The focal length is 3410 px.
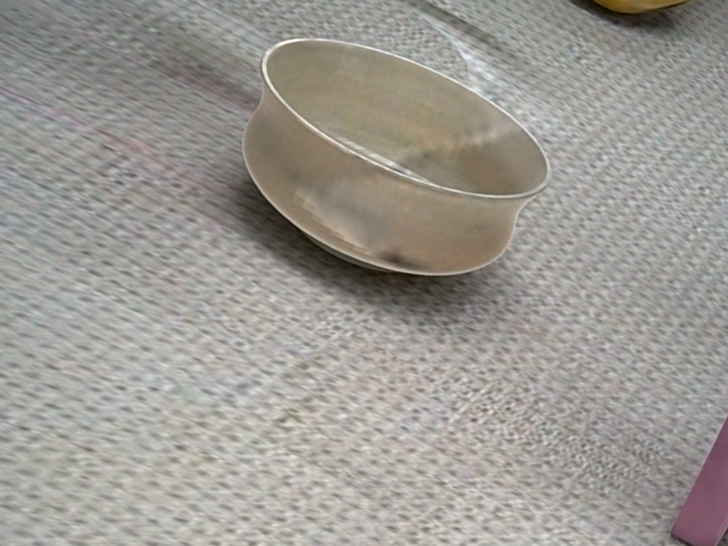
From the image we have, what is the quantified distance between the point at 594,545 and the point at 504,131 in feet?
0.742

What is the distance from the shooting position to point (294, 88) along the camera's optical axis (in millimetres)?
1330

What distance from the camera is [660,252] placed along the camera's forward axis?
4.689ft

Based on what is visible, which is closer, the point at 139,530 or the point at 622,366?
the point at 139,530

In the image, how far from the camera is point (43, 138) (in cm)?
129.2

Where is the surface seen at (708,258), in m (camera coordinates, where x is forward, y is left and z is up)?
(1.444, -0.146, 0.006)

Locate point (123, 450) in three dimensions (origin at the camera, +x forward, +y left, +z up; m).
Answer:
(1.102, 0.078, -0.057)

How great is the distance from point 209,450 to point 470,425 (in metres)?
0.128

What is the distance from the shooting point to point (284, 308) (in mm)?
1242

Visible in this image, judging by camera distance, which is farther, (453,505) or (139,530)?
(453,505)

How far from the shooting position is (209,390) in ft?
3.814

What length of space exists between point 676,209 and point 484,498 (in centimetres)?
34.0

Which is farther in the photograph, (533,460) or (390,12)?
(390,12)

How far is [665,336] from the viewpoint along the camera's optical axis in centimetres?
135.3

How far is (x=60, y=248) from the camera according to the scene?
1.214 metres

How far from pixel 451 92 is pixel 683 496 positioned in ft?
0.690

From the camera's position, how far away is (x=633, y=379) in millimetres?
1304
